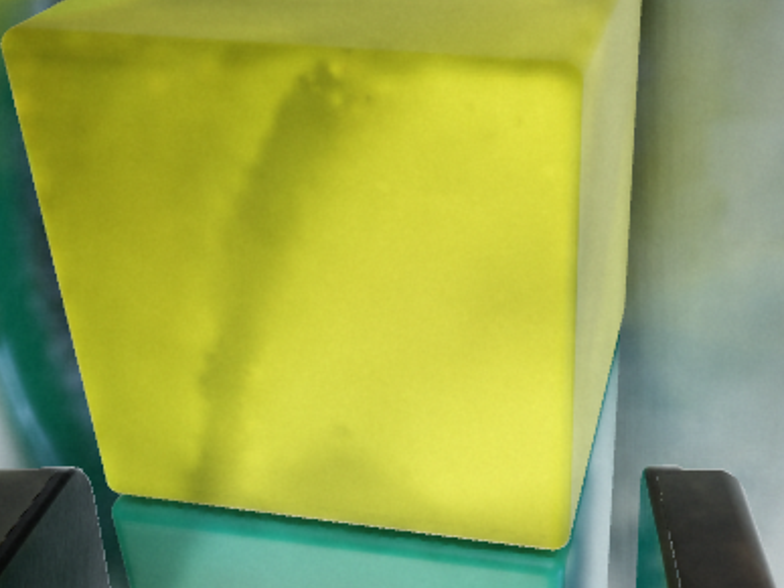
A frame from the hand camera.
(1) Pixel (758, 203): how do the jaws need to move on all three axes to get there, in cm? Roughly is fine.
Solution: right: 3 cm, up: 3 cm and forward: 1 cm
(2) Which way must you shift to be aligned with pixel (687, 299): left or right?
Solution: right
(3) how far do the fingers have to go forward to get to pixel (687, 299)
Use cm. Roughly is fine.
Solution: about 1 cm
